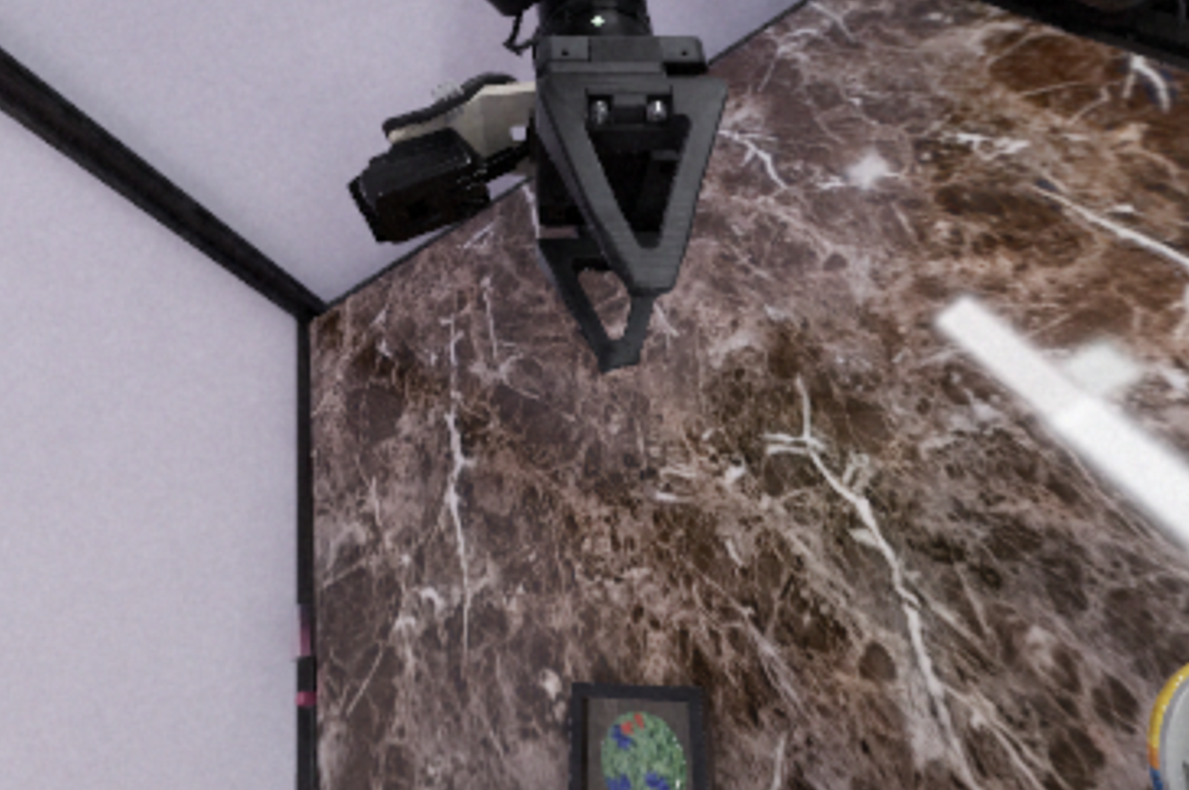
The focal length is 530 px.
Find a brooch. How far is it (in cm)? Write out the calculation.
Position in the image: (651, 758)
Edge pixels: (601, 765), (685, 765)
Size in pixels = 685 - 601 = 84 px
Physical size ~ 4.2 cm
Depth = focal length * physical size / size in pixels = 530 * 4.2 / 84 = 26.5 cm
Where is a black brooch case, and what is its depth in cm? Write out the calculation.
Position in the image: (586, 749)
Edge pixels: (569, 755), (712, 755)
Size in pixels = 712 - 569 = 143 px
Physical size ~ 7.1 cm
Depth = focal length * physical size / size in pixels = 530 * 7.1 / 143 = 26.3 cm
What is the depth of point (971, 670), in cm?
23.9
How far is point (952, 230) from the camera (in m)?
0.349
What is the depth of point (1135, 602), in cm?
22.9
